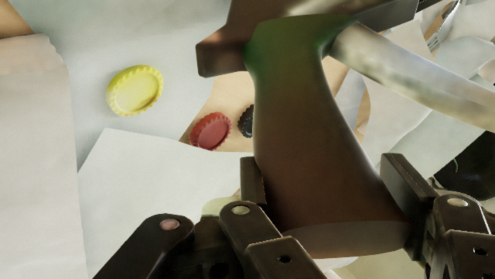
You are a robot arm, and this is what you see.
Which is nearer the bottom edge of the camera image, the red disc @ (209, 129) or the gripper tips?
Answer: The gripper tips
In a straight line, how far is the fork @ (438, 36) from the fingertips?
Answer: 29.2 cm
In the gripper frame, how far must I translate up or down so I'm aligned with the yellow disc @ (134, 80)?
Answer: Up 1.8 cm
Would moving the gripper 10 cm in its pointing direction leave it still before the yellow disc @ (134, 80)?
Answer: Nope
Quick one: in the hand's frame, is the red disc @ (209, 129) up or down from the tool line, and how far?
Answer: Down 3.0 cm
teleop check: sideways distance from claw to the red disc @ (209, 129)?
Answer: Left 4.8 cm
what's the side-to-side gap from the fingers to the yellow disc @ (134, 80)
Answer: Left 8.3 cm
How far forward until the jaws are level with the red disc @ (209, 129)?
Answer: 14.1 cm
